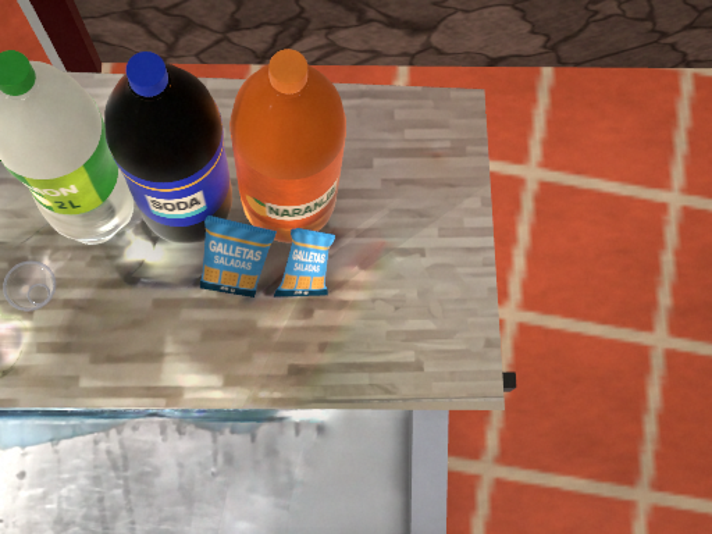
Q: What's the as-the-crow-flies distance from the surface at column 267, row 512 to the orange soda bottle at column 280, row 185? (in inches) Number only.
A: 17.0
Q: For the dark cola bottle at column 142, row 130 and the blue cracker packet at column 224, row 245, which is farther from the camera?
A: blue cracker packet
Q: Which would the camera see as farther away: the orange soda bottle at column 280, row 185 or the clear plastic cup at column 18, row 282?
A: clear plastic cup
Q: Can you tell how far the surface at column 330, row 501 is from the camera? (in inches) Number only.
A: 43.6
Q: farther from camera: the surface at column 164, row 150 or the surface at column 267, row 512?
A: surface at column 267, row 512
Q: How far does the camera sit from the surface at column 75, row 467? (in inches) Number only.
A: 43.1
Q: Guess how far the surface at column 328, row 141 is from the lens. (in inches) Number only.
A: 32.2
